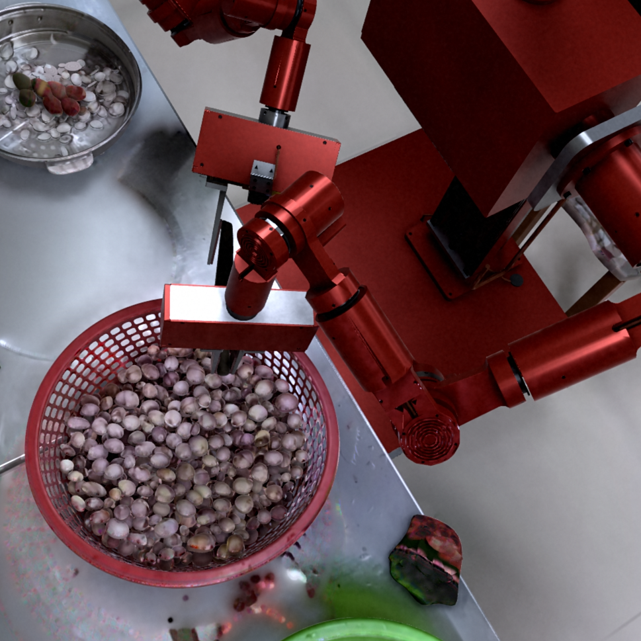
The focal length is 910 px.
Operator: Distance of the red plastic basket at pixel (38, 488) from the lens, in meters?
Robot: I'd estimate 1.093 m.
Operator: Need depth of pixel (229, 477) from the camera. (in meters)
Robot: It's about 1.188 m away.
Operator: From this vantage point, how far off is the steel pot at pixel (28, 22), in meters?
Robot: Close to 1.447 m.
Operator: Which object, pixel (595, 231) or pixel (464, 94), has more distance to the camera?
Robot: Pixel (595, 231), it's more distant.
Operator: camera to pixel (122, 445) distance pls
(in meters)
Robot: The depth is 1.174 m.
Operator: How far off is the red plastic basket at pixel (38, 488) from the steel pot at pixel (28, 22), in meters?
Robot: Around 0.772 m, point to point.
